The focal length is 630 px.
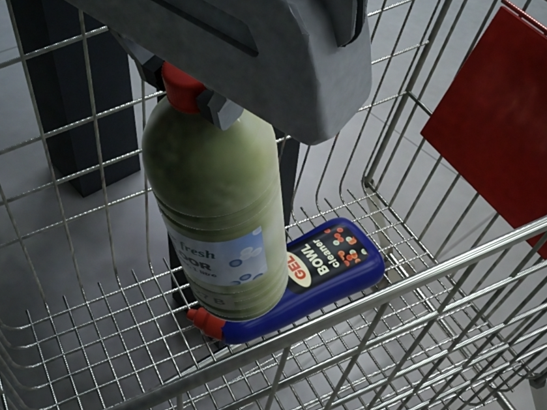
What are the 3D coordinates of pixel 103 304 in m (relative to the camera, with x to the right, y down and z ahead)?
(-0.309, 0.182, 1.170)

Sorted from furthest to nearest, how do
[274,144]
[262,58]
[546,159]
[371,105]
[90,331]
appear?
[90,331]
[371,105]
[546,159]
[274,144]
[262,58]

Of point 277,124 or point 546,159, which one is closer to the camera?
point 277,124

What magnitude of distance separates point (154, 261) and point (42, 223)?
247mm

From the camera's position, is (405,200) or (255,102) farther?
(405,200)

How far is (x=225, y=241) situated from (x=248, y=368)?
757 millimetres

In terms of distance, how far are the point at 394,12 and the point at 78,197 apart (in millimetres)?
1164

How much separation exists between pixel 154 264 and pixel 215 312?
770 millimetres

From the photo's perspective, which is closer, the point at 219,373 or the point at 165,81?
the point at 219,373

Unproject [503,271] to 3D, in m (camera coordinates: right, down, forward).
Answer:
(0.472, 0.136, 1.286)

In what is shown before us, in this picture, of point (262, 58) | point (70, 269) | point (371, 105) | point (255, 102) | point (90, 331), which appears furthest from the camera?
point (70, 269)

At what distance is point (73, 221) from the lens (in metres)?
1.30

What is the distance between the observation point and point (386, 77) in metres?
1.72

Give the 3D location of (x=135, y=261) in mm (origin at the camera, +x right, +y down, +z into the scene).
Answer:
(-267, 110, 1240)

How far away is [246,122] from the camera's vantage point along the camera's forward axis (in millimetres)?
346

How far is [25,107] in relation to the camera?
152.6 centimetres

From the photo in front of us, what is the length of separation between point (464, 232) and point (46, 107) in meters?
0.90

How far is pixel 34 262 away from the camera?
4.014 feet

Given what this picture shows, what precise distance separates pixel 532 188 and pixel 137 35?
1.512ft

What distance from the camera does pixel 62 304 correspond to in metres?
1.17

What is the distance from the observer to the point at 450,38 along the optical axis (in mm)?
1884

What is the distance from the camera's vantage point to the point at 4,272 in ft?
3.95

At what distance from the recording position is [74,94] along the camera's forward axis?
116.1 centimetres
